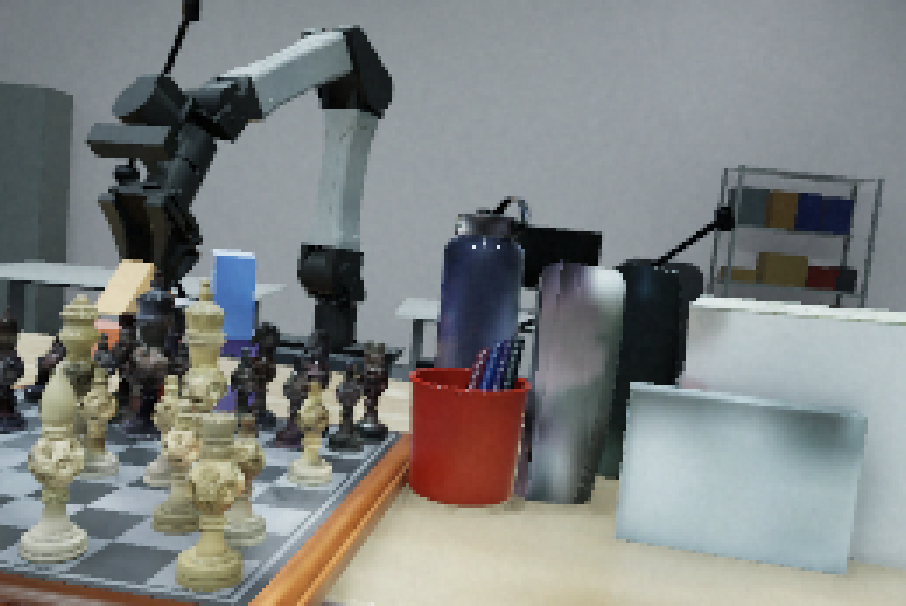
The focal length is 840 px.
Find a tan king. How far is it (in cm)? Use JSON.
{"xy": [201, 331], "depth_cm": 55.4}
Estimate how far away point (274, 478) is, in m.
0.55
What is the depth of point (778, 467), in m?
0.52
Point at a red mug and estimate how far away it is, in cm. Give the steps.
Location: (484, 453)
Opposite edges: (409, 437), (520, 437)
Size in pixels = 520 − 409 = 111 px
Real size ≈ 7.8 cm
Distance = focal length × real size / size in pixels = 840 × 7.8 / 111 = 59.0 cm
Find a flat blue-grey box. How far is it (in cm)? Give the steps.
Location: (813, 453)
Opposite edges: (623, 463), (856, 493)
Size in pixels = √((856 − 623)² + (493 − 463)²) = 235 px
Real size ≈ 13.9 cm
Distance = focal length × real size / size in pixels = 840 × 13.9 / 235 = 49.7 cm
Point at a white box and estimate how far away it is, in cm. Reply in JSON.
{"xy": [900, 530], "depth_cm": 53.8}
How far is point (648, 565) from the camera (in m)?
0.51
